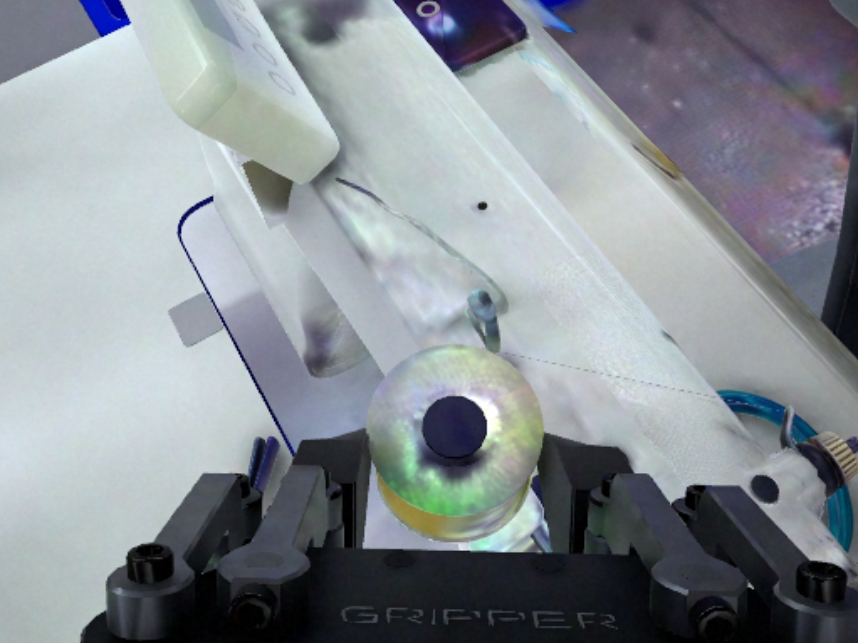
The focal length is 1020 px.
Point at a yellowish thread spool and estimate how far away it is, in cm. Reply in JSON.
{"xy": [452, 460], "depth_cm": 21.4}
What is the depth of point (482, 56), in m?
0.71
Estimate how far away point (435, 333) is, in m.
0.34
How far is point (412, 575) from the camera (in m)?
0.14
